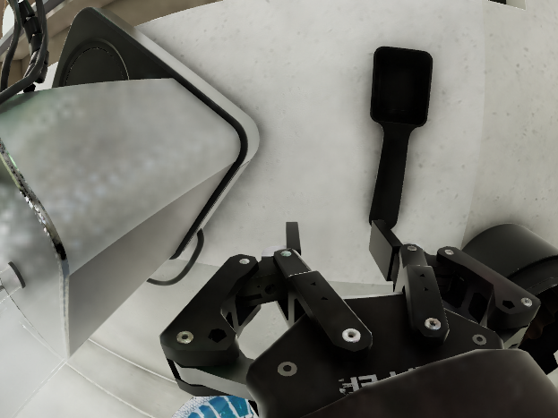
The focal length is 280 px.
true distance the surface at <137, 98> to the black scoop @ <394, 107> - 0.182 m
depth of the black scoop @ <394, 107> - 0.193 m
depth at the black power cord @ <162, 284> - 0.317 m
